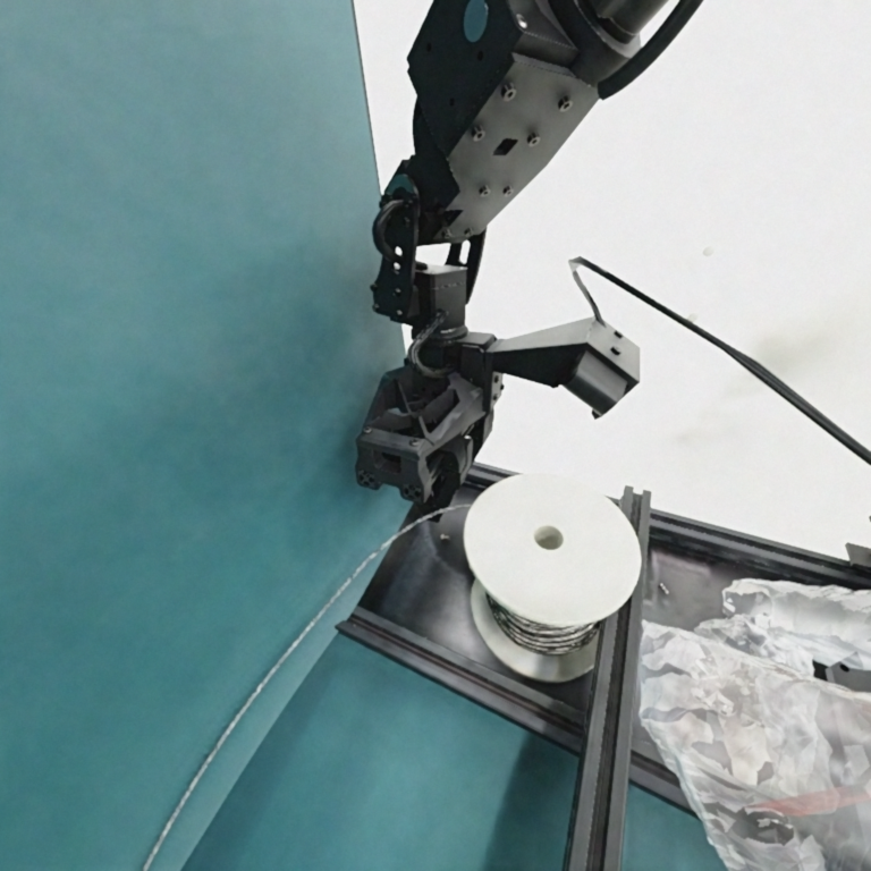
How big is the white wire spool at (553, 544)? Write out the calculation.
Physical span ≈ 12.9 cm
Endpoints: (495, 657), (585, 484)
Span in pixels = √((585 − 495)² + (657 − 484)²) = 195 px
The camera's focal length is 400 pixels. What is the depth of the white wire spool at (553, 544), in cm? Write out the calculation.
Depth = focal length × physical span ÷ span in pixels = 400 × 12.9 ÷ 195 = 26.5 cm
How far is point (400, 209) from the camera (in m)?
0.199
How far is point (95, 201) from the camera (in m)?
0.134
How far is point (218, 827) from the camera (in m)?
0.211
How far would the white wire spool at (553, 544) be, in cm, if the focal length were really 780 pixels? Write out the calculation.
Depth = focal length × physical span ÷ span in pixels = 780 × 12.9 ÷ 195 = 51.6 cm
